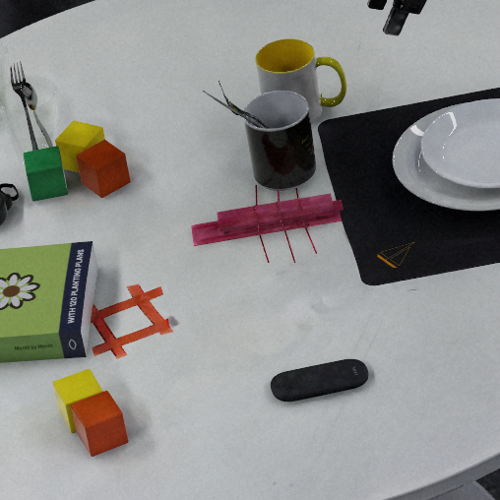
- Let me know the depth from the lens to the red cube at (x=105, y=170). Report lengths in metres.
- 3.52 m
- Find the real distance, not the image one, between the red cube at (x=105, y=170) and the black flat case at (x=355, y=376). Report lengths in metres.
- 0.54 m
